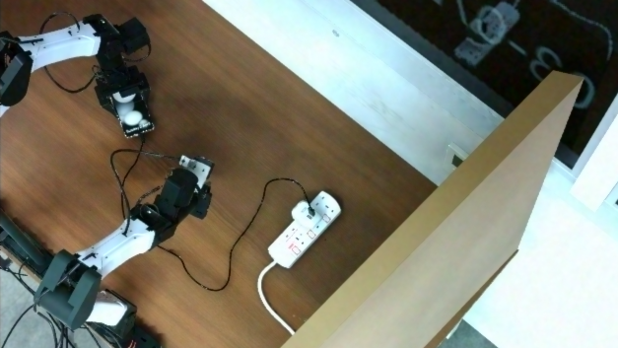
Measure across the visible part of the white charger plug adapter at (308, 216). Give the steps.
Real size ≈ 6.7 cm
Opposite edges: (295, 206), (318, 224)
Size in pixels = sqrt((318 - 295)^2 + (224 - 206)^2) = 29 px
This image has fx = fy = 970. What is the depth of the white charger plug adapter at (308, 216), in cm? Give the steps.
Depth = focal length * real size / size in pixels = 970 * 6.7 / 29 = 224.1 cm
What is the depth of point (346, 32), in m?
2.08
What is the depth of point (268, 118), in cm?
240.1
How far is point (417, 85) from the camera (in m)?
2.05
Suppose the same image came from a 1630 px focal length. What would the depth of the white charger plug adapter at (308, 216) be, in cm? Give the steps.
Depth = focal length * real size / size in pixels = 1630 * 6.7 / 29 = 376.6 cm
